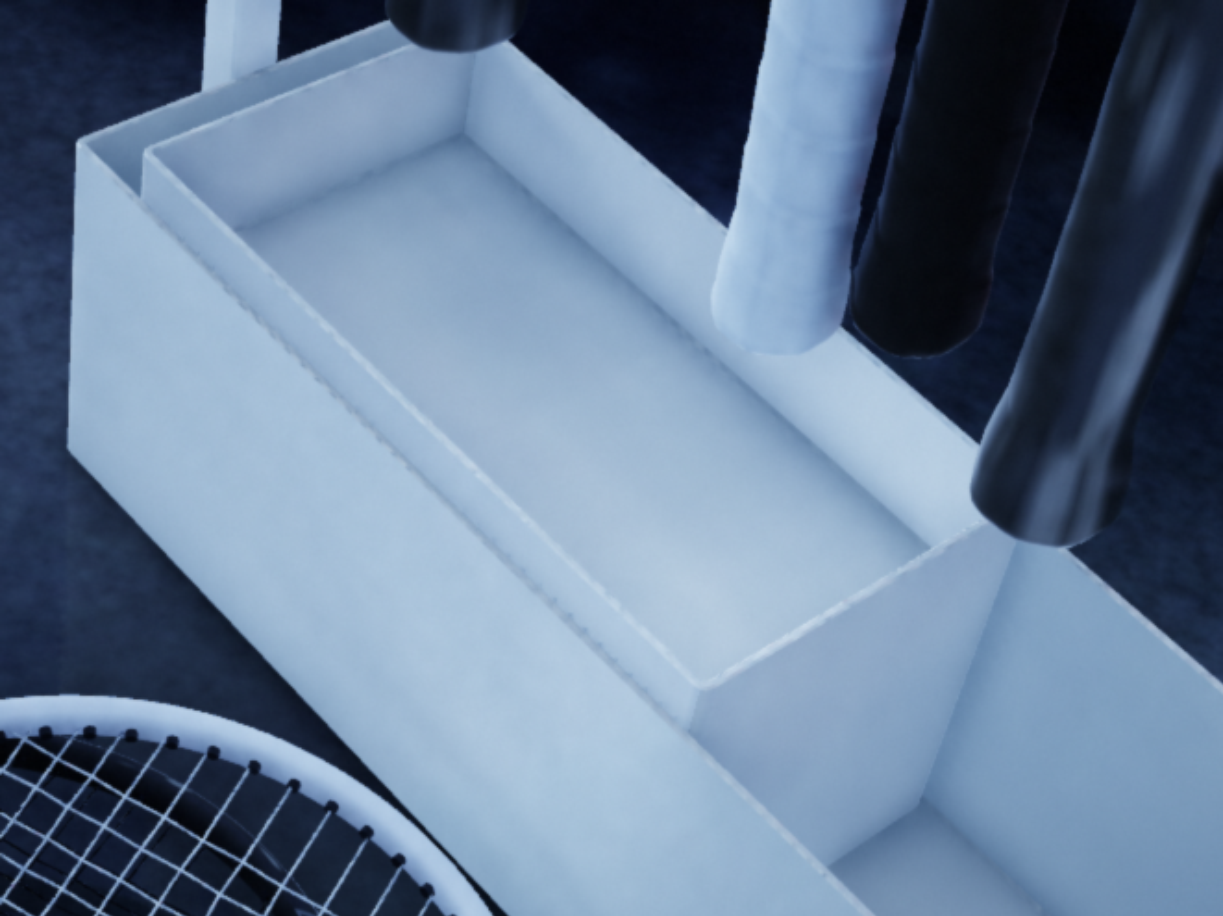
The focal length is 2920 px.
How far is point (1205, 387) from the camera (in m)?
0.804
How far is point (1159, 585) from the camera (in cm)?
74.8
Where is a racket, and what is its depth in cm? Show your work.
Pixel: (807, 163)
Opposite edges: (744, 160), (865, 184)
Span in pixels = sqrt((865 - 744)^2 + (184 - 160)^2) = 123 px
Actual span: about 2.4 cm
Depth = focal length * actual span / span in pixels = 2920 * 2.4 / 123 = 57.0 cm
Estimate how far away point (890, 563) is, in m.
0.630
